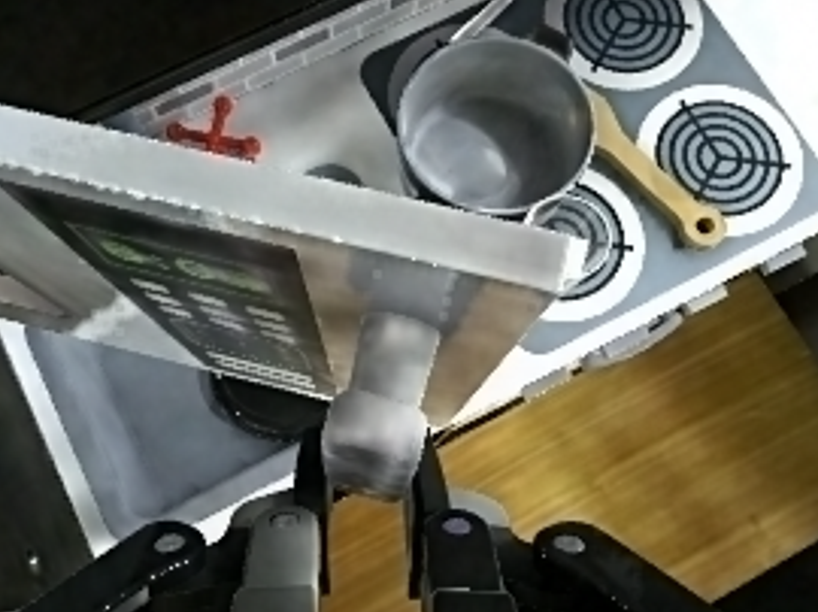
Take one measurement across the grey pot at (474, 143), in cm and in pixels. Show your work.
Real span ≈ 12.5 cm
Edges: (397, 124), (596, 124)
Apparent span = 596 - 397 = 199 px
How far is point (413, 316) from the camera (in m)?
0.116
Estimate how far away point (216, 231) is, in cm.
10.0
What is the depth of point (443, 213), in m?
0.092
